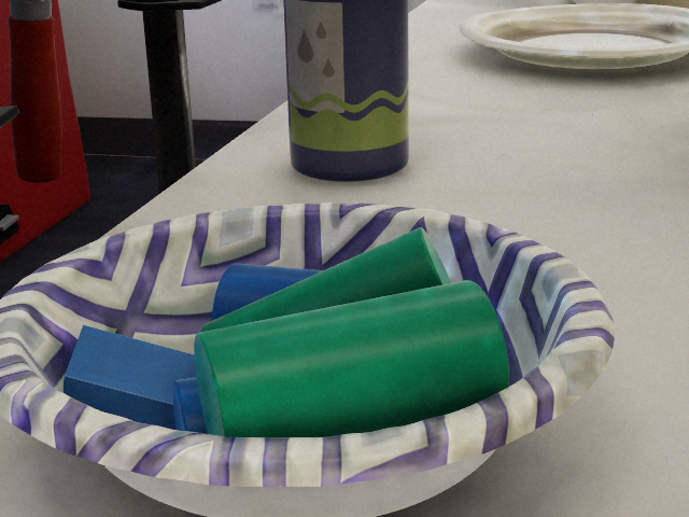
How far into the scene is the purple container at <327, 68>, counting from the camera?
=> 48.3 centimeters
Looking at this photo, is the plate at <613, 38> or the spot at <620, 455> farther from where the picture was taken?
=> the plate at <613, 38>
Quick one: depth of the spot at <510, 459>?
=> 29.7 centimeters
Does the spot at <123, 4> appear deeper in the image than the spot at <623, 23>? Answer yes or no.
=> no
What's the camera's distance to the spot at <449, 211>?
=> 46.5 centimeters
